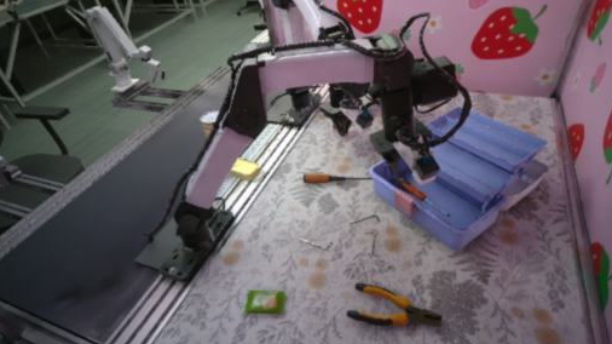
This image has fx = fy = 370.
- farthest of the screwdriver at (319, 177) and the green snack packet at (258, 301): screwdriver
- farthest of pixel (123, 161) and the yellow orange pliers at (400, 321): pixel (123, 161)
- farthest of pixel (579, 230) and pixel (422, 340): pixel (579, 230)
